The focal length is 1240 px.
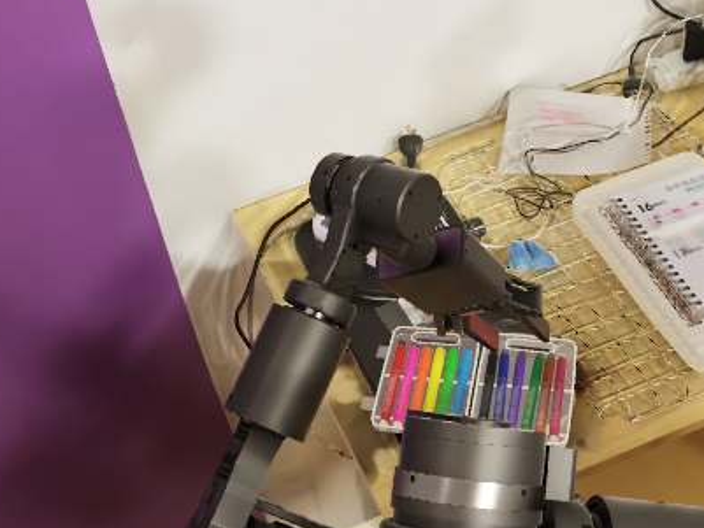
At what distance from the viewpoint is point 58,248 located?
164.0 centimetres

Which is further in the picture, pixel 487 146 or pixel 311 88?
pixel 487 146

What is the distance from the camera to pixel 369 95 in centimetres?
167.1

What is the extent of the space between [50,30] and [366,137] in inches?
18.68

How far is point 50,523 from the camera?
6.570 ft

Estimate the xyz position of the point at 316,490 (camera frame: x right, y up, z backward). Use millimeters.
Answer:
(-63, -407, -2232)

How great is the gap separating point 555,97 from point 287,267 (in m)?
0.465

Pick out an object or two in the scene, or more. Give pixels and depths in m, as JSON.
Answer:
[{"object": "black usb charger", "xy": [696, 44], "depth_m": 1.730}, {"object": "plastic marker case", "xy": [406, 334], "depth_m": 1.442}, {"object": "white spiral notebook", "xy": [703, 239], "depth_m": 1.452}]

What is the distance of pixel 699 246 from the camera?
1445 mm

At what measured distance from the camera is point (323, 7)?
155.0 centimetres

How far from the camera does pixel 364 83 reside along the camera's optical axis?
1654mm

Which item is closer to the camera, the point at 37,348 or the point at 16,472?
the point at 37,348

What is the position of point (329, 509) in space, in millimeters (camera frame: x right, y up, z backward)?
(-42, -452, -2288)

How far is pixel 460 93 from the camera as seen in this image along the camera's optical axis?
1.732 m

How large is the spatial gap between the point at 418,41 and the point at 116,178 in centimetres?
43.3

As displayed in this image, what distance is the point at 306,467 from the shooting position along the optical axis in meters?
2.175

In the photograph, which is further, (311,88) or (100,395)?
(100,395)

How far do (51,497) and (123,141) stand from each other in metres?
0.677
